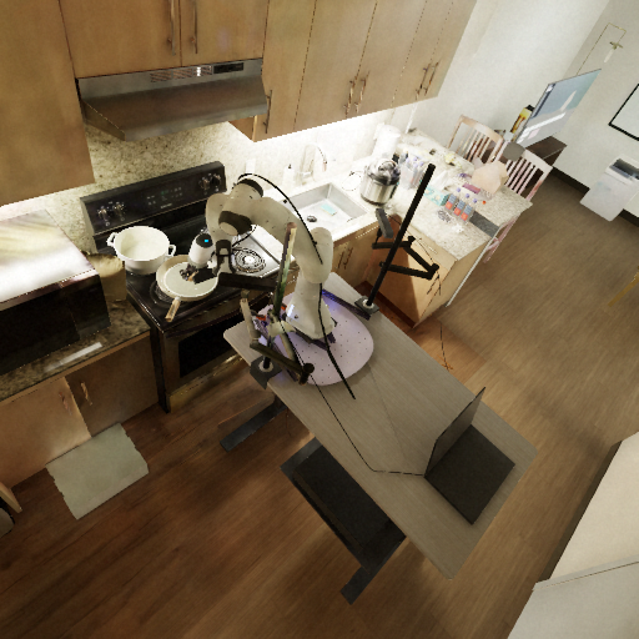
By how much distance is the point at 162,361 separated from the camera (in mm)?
2168

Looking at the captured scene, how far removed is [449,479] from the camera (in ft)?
5.093

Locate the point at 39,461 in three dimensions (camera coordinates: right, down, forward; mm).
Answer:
(-1385, 700, 2121)

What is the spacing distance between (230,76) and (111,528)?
7.241 ft

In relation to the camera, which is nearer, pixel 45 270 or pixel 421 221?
pixel 45 270

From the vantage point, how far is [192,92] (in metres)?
1.644

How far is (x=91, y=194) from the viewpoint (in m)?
2.009

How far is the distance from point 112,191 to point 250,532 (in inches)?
73.39

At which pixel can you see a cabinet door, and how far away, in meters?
[122, 390], 2.213 meters

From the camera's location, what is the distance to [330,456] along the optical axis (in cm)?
220.6

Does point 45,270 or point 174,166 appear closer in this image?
point 45,270

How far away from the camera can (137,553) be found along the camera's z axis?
84.02 inches

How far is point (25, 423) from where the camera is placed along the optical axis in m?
1.868

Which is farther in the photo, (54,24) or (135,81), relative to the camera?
(135,81)

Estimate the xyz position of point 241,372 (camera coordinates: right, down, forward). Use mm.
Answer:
(-530, 360, 2914)

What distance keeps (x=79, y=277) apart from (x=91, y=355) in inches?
14.43

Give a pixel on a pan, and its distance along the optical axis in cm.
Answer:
(177,300), 196.1 cm

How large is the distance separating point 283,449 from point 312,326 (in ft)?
3.863

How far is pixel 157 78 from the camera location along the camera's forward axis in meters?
1.551
